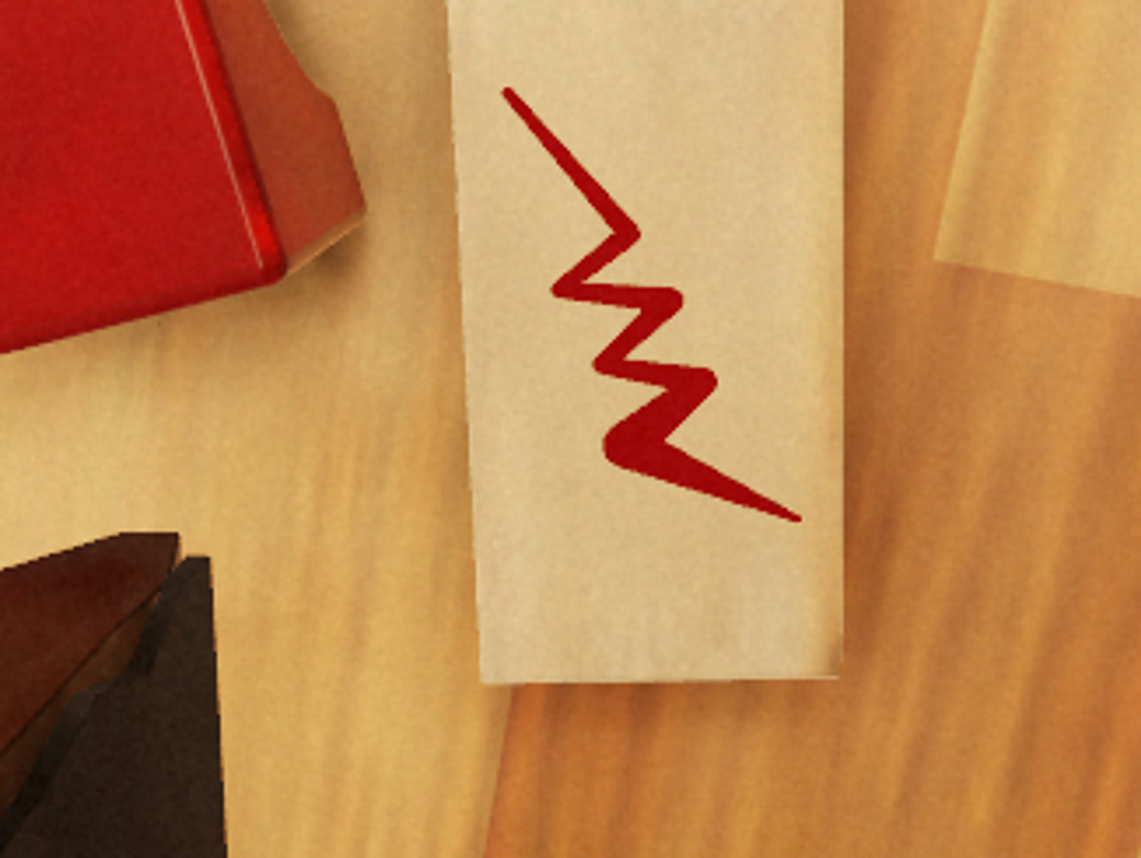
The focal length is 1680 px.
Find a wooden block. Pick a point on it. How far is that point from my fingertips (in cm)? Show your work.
Where the fingertips would meet: pixel (707, 765), depth: about 9.1 cm
Wooden block: pixel (694, 485), depth: about 12.7 cm
Ahead = object depth - fingertip depth = 12.7 - 9.1 = 3.6 cm
Right of the fingertips: about -0.1 cm
Down from the fingertips: about -1.2 cm
Straight-line distance = sqrt(ahead^2 + right^2 + down^2) = sqrt(3.6^2 + (-0.1)^2 + (-1.2)^2) = 3.8 cm
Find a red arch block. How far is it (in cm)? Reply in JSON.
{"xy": [26, 43], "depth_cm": 10.5}
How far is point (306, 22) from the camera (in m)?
0.135
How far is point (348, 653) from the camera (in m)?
0.147
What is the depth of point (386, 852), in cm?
15.1
